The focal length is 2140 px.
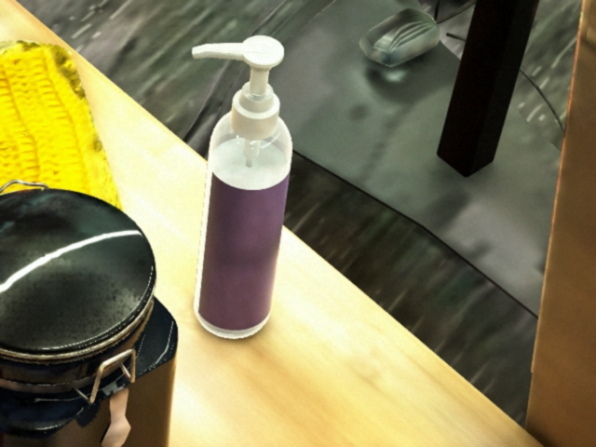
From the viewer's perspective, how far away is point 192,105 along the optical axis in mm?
2791

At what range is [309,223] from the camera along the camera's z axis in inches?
105.20

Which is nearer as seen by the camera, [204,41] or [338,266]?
[338,266]

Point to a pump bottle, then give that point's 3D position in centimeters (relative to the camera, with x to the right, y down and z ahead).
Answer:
(235,304), at (-3.6, 4.7, 123.9)

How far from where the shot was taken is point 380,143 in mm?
2440

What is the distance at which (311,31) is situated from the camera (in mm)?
2563

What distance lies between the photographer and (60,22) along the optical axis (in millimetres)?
2872

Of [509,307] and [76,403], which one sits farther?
[509,307]

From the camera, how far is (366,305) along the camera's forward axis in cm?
129.4

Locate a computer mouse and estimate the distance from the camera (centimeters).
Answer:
(383, 41), 250.4 centimeters

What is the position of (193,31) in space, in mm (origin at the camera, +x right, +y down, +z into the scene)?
(-141, -260, 2888)

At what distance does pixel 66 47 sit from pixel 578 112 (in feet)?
1.645

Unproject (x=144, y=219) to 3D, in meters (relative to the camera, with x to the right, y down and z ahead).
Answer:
(-0.095, -0.003, 1.325)

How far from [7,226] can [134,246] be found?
0.064 meters

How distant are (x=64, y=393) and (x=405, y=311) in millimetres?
1554

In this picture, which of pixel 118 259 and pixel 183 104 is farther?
pixel 183 104

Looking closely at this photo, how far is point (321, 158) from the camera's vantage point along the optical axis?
2.408 m

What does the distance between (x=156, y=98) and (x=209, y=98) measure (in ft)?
1.185

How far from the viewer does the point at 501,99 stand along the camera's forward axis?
2355 millimetres
